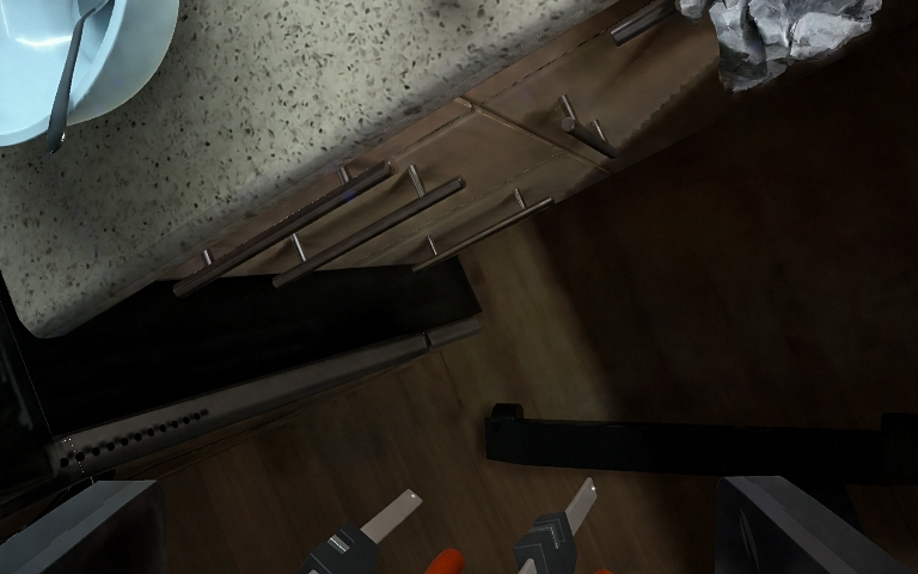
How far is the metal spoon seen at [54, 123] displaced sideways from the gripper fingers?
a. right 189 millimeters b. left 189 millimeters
b
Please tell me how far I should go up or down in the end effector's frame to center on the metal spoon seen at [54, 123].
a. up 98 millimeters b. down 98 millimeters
a
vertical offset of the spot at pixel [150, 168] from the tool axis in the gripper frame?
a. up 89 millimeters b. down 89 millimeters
a
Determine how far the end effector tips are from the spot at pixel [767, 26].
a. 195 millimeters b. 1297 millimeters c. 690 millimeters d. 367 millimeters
d
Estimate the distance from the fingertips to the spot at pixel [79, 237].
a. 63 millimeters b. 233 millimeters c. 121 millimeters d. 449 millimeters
d
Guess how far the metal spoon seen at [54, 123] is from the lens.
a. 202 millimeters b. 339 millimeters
b
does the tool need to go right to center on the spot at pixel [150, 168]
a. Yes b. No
b
